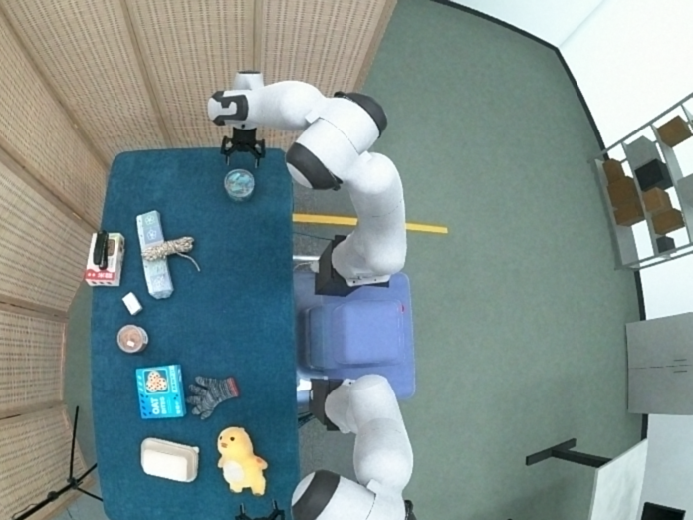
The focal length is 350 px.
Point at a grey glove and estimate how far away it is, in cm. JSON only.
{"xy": [222, 387], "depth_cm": 104.7}
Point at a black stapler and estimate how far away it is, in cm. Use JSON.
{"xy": [102, 253], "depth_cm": 97.8}
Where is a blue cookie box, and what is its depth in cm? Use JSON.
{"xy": [167, 387], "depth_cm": 97.9}
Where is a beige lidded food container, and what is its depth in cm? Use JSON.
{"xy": [184, 468], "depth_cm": 92.6}
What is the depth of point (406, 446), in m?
0.541
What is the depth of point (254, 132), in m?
0.995
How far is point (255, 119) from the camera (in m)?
0.684
